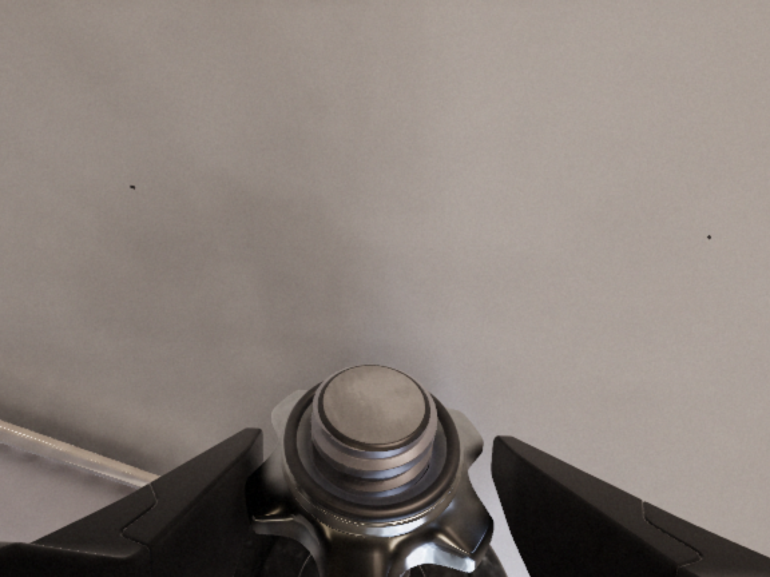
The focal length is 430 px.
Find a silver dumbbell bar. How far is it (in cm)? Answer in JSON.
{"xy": [381, 437], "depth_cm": 7.6}
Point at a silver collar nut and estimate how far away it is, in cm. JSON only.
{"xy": [317, 505], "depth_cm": 7.7}
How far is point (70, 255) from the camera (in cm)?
12.6
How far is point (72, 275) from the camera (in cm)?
12.8
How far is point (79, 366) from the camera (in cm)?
14.2
